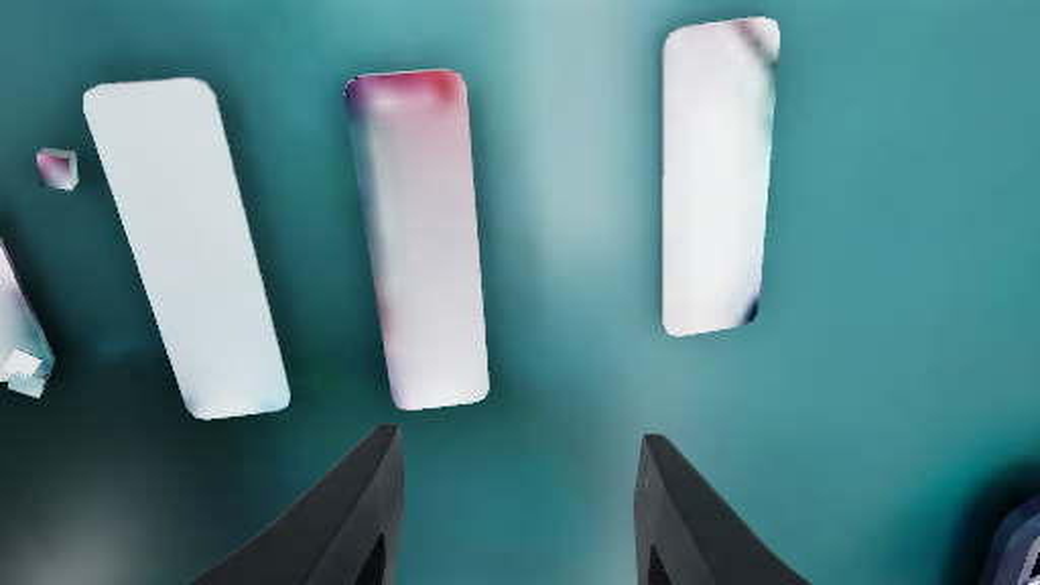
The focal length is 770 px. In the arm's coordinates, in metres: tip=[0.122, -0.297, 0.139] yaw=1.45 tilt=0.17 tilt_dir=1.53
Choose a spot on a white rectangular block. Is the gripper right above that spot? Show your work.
White rectangular block: pixel (734, 57)
Where the gripper would land: (488, 306)
Gap right in the picture ≈ 0.040 m
Gap up in the picture ≈ 0.047 m
Picture right, in the arm's axes = (cos(yaw), sin(yaw)) = (cos(1.45), sin(1.45)) = (0.121, 0.993)
Picture up, in the arm's axes = (-sin(yaw), cos(yaw)) = (-0.993, 0.121)
Move = gap right * picture right + gap up * picture up = 0.040 * (0.121, 0.993) + 0.047 * (-0.993, 0.121) = (-0.042, 0.045) m
Target = tip + move = (0.122, -0.297) + (-0.042, 0.045) = (0.080, -0.252) m
Length of the move = sqrt((-0.042)^2 + 0.045^2) = 0.062 m
Lined up (within 0.02 m)? 0.062 >= 0.02, so no
